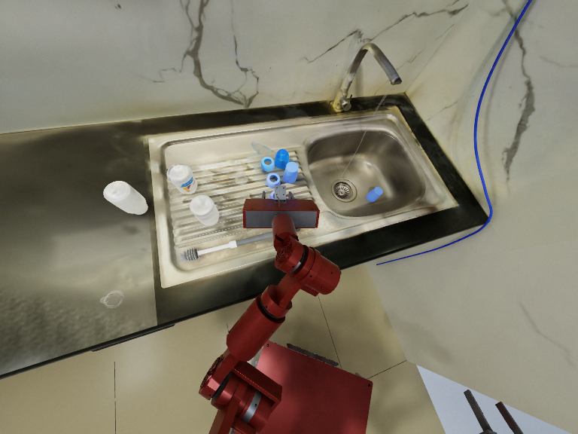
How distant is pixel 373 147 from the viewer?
2.734ft

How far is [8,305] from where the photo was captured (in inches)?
16.61

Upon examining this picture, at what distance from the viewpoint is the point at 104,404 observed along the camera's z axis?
39.86 inches

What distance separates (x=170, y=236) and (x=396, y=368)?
1.520 m

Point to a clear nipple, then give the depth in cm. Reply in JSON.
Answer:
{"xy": [117, 297], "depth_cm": 44.4}

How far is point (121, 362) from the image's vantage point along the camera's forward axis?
42.57 inches

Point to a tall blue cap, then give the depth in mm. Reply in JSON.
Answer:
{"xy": [290, 169], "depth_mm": 574}

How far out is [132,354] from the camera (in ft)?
3.606

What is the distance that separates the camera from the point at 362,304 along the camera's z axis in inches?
53.43

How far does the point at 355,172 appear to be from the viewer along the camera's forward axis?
34.97 inches

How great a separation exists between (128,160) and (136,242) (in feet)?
0.843

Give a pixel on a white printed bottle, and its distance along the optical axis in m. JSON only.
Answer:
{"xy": [184, 180], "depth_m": 0.490}

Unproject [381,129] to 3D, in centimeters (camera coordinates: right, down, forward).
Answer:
(36.0, -33.7, 76.9)

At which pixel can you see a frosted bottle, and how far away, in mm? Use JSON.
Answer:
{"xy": [120, 190], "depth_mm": 442}

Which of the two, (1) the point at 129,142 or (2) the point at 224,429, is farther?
(1) the point at 129,142

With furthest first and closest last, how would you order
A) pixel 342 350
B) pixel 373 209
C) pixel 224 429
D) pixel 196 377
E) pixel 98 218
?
pixel 342 350 > pixel 196 377 > pixel 373 209 > pixel 98 218 > pixel 224 429

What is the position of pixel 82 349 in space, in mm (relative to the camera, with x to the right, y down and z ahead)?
(-429, 276, 412)

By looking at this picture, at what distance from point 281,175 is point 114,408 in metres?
1.454

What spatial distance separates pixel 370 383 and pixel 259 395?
91.8 centimetres

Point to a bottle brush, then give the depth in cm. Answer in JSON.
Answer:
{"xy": [190, 254], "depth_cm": 48.8}

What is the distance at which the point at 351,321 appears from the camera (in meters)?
1.308

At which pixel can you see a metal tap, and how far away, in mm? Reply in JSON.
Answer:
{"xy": [392, 74], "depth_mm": 508}

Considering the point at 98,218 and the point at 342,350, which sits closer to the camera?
the point at 98,218
